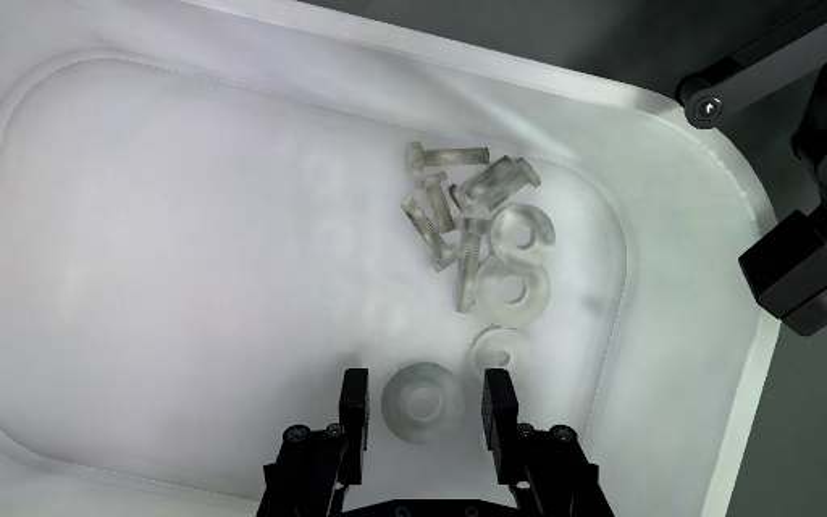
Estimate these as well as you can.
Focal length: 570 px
What's the planar correction from the current tool axis to the bolt @ column 469, row 159 in centimeters? Tell me briefly.
Jog 1.5 cm right and 6.5 cm up.

Could you estimate how far the small washer @ column 507, row 343 is from the fingertips of the gripper in centimeters? Tell me briefly.
Looks like 3.5 cm.

Is the gripper pointing at point column 383, row 406 tightly enough, meaning within 3 cm? Reply YES or NO.
YES.

Point column 191, row 46 - right of the hand or not? Reply YES or NO.
NO.

what's the side-to-side gap from the fingers to point column 113, row 299
[centimeters] Tell me briefly.
Around 10.5 cm left.

Question for the scene: gripper goes 7 cm ahead in its facing direction — is the bolt @ column 469, row 159 still beyond it? Reply YES or NO.
NO.

Camera distance of point column 113, row 299 in centimeters? Tell me briefly.
Roughly 19.2 cm from the viewpoint.

